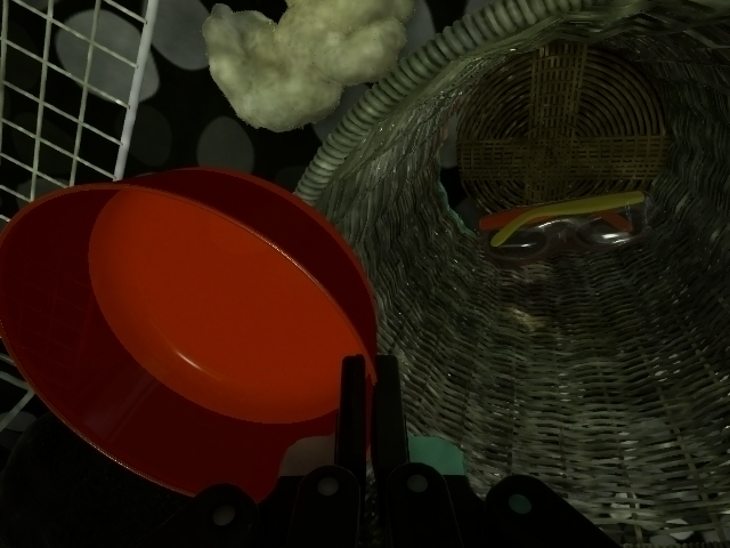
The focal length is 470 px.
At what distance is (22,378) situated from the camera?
650 mm

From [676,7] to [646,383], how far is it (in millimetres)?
249

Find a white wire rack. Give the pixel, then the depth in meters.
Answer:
(144, 58), 0.285 meters

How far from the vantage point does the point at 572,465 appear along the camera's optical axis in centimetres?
29.7

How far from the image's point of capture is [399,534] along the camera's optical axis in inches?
3.20

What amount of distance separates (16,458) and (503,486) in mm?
803

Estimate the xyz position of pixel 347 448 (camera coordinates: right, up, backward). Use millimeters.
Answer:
(-4, -37, -101)

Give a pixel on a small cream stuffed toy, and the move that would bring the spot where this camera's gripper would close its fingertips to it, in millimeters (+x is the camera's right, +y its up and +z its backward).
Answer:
(305, 67), offset (-47, 186, -223)

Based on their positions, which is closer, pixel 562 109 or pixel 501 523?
pixel 501 523

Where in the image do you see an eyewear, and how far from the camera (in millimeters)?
(518, 234), 411 millimeters

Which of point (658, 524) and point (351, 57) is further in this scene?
point (351, 57)

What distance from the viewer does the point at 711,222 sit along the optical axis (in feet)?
1.064

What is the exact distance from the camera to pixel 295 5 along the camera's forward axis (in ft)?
1.163

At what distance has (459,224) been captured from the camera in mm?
432

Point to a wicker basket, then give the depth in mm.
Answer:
(378,204), 289 mm

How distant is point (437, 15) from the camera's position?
0.369 meters

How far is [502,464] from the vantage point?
0.991 ft

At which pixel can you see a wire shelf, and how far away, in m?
(14, 381), 0.429 m

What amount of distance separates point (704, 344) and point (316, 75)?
0.324m

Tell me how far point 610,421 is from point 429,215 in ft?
0.654

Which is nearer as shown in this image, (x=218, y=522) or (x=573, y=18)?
(x=218, y=522)

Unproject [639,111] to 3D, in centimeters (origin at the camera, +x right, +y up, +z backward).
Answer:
(21.6, 12.8, -37.3)
